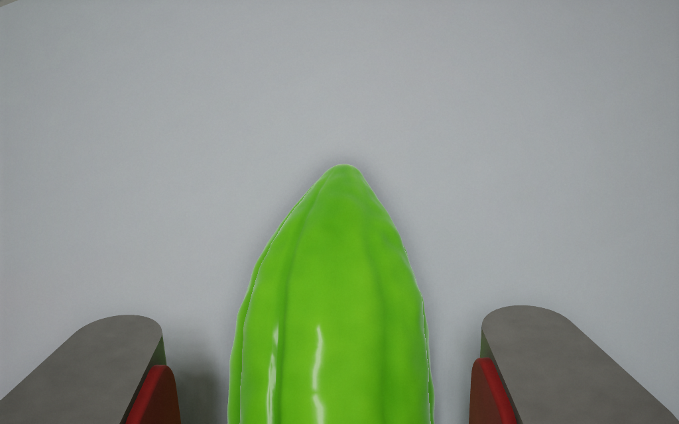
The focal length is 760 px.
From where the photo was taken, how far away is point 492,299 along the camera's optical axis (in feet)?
0.710

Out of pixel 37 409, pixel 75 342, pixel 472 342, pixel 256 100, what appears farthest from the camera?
pixel 256 100

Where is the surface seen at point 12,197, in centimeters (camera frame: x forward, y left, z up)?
(22.6, 9.7, 0.4)

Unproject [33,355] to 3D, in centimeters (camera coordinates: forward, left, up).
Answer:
(21.2, 8.6, -4.0)

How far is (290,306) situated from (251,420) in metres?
0.026

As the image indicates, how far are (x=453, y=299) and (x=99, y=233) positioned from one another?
0.345 ft

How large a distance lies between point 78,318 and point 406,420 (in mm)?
102

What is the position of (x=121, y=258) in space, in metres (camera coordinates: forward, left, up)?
(0.220, 0.063, -0.013)

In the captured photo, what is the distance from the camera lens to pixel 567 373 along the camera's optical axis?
0.141m

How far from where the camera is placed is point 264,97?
23.5 centimetres

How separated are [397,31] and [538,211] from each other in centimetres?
7.3

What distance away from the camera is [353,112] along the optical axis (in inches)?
9.20

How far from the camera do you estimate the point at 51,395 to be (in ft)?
0.455

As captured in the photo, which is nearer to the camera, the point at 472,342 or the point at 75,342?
the point at 75,342

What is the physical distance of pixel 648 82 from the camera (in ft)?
0.777

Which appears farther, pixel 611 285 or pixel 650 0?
pixel 650 0

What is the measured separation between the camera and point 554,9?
9.63 inches

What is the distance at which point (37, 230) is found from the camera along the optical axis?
8.76 inches

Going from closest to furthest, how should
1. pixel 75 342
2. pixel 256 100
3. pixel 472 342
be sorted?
pixel 75 342
pixel 472 342
pixel 256 100

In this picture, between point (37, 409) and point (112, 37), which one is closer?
point (37, 409)

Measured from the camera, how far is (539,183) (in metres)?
0.227

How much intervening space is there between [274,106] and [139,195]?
1.94 inches
